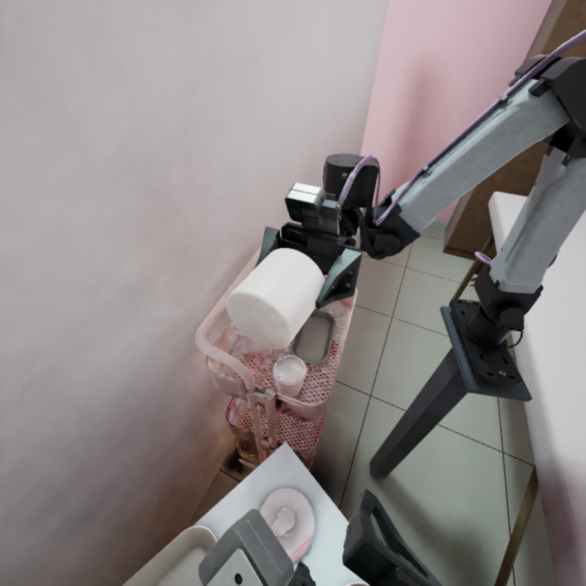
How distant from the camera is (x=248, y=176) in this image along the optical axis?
2.194 ft

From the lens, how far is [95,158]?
0.34 meters

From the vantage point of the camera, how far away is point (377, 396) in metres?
1.40

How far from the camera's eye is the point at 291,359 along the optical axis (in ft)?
2.10

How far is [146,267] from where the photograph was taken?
470 millimetres

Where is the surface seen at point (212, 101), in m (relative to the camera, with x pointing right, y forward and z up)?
(-0.144, 0.491, 0.343)

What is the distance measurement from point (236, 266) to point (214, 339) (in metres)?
0.21

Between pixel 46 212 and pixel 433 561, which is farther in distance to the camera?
pixel 433 561

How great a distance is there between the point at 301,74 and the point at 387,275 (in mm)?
1609

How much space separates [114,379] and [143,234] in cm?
26.0

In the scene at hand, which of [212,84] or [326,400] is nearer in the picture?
[212,84]

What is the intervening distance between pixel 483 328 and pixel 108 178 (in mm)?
645

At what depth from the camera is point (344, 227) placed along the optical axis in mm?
392

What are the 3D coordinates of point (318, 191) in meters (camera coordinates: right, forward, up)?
(0.028, 0.299, 0.111)

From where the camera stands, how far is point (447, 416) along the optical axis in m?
1.33

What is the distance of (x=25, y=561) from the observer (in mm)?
431

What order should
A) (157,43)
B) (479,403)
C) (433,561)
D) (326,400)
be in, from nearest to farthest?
(157,43), (326,400), (433,561), (479,403)
